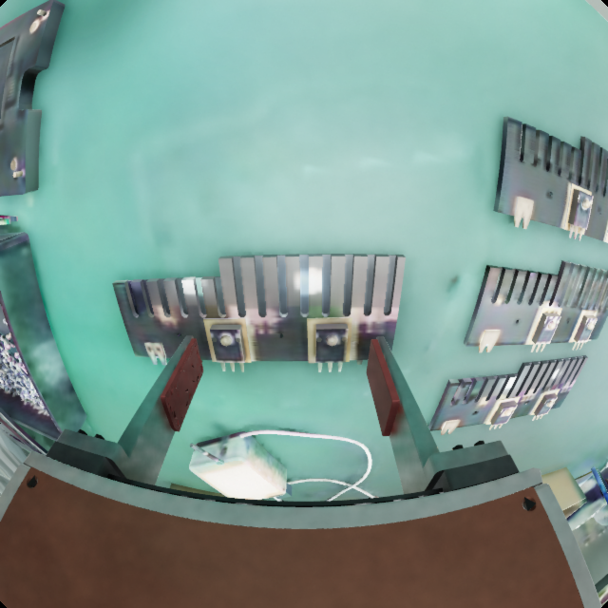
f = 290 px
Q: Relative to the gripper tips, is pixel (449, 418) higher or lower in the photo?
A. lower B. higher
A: A.
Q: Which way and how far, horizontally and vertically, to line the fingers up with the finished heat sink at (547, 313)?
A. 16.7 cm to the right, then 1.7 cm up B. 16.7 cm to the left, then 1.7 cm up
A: A.
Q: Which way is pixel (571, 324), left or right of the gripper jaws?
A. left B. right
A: B.
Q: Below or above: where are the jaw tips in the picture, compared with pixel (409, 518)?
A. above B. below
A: A.
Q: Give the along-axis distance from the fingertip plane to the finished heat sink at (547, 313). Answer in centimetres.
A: 1.0 cm.
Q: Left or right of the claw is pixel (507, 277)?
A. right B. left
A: A.
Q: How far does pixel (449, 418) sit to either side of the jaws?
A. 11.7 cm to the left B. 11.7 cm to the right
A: B.
